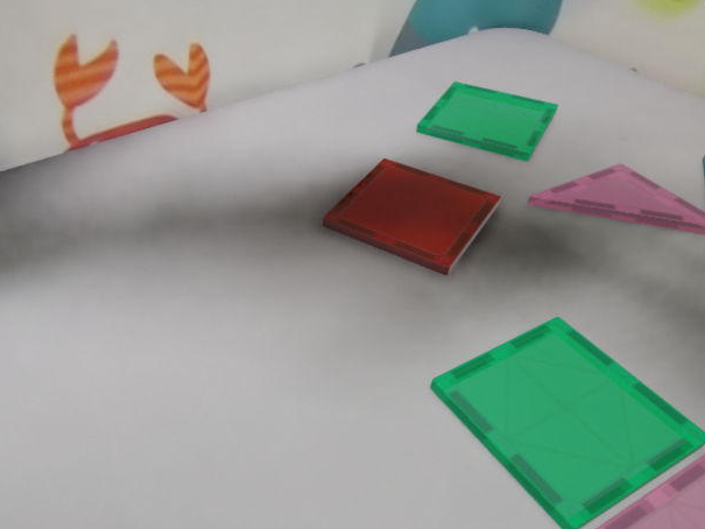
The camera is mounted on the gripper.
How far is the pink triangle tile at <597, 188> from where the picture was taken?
0.37 m.
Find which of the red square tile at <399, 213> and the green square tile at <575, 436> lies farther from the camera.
The red square tile.
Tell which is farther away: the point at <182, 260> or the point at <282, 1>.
The point at <282, 1>.
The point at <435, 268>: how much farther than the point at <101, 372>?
0.07 m.
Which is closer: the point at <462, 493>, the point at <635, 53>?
The point at <462, 493>.
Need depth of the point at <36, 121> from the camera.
0.35 m.
